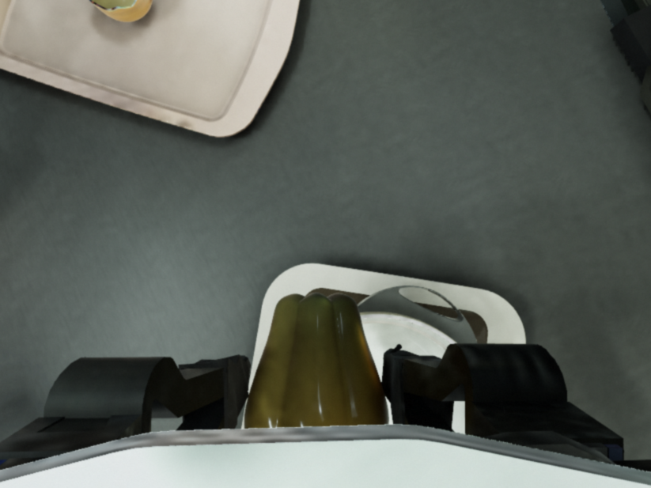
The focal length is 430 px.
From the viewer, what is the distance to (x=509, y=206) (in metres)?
0.29

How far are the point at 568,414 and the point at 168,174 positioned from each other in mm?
284

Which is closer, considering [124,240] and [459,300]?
[459,300]

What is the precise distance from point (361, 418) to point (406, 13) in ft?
0.93

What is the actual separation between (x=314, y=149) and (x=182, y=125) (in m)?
0.09

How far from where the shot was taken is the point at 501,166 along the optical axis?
0.30m

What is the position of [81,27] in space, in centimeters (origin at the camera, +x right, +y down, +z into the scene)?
(-17.8, -15.9, 30.6)

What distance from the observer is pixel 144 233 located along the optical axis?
0.30 meters

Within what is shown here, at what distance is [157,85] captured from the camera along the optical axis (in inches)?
11.91

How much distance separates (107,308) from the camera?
0.30m

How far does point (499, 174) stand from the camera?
0.30 metres

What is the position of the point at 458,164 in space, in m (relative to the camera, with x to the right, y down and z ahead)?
(0.094, -0.056, 0.297)

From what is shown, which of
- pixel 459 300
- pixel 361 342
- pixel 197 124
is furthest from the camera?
pixel 197 124

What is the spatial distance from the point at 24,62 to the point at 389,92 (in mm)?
261

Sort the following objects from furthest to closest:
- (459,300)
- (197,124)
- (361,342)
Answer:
(197,124) > (459,300) > (361,342)

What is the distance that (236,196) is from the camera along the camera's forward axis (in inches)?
11.79

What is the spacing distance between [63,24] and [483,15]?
308 millimetres

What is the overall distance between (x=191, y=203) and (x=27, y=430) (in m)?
0.23

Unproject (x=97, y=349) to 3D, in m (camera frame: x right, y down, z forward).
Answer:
(-0.154, 0.071, 0.296)

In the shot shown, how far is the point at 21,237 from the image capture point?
0.30 meters

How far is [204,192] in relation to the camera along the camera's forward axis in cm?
30.0

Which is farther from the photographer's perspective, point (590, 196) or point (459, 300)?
point (590, 196)
